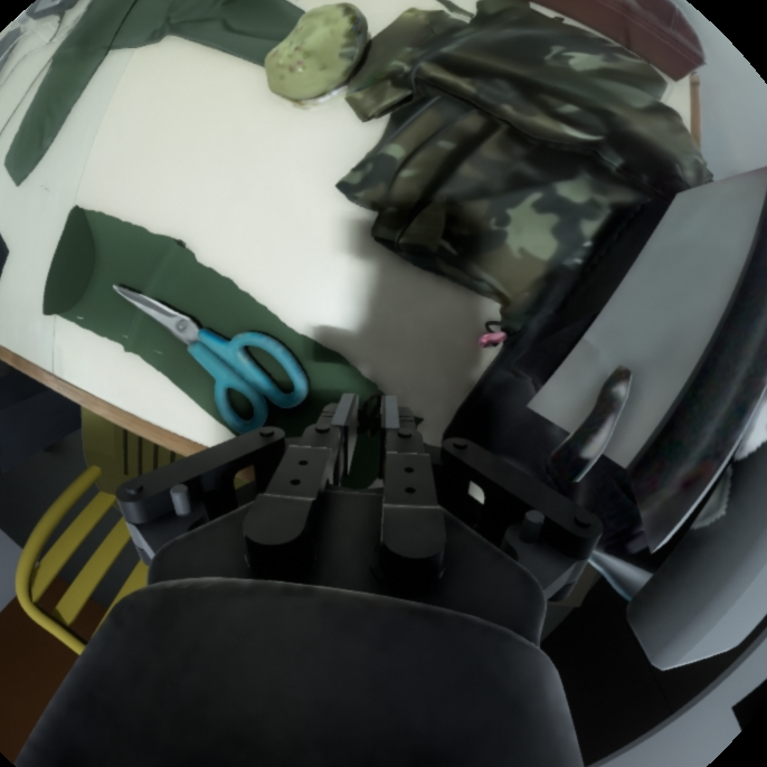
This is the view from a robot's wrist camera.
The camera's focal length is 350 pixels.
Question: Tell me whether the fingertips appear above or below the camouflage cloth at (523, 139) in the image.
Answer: below

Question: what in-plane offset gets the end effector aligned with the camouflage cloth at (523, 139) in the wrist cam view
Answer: right: 102 mm; up: 168 mm

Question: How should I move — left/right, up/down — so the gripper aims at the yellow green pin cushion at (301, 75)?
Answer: left: 57 mm; up: 227 mm

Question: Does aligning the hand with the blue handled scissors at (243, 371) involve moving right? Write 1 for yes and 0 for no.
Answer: 0

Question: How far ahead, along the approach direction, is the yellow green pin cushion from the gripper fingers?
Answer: 107 mm

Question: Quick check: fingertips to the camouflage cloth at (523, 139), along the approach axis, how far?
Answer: 91 mm

